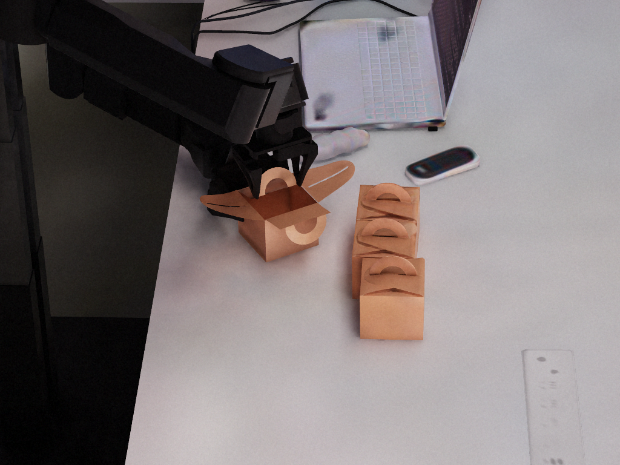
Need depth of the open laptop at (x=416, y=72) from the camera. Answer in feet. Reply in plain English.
It's 13.5 feet away.
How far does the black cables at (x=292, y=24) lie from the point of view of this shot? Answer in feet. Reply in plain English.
The black cables at (x=292, y=24) sits about 14.0 feet away.
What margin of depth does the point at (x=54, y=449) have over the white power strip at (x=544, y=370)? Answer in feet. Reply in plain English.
2.1 feet.
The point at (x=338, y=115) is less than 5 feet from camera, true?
no
